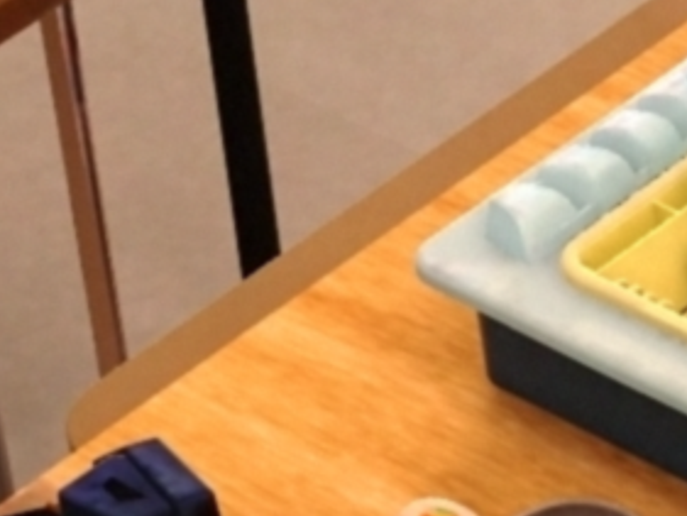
How far does the yellow dish rack located at (651,272) sit from pixel (548,250), in m?
Answer: 0.04 m
depth from camera for pixel (546,265)
Measure in m.
Answer: 2.25 m
I'd like to know the distance between pixel (150,441) and pixel (113,502). Measure in m.
Answer: 0.04 m
Based on this photo, what's the distance between pixel (546,265) and pixel (609,135), in m?
Answer: 0.07 m
Now find how far pixel (487,358) is from pixel (211,514). Measure in m.
Answer: 0.19 m
Give the depth of the yellow dish rack located at (651,272) relative to the camera. Measure in m.
Answer: 2.26 m
